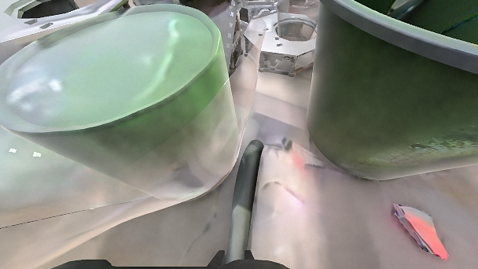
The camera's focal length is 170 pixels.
How far up or down in the gripper frame must the TCP shift to be aligned with the pink scrap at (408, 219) (centimeters)? Answer: Offset is 1.3 cm up.
How far forward along the gripper's axis does the pink scrap sit relative to the gripper's fingertips (centimeters)? Answer: Looks like 2.0 cm.
Sideways move to line up with the pink scrap, please. I need it in centimeters. Answer: Probably 13.8 cm right.
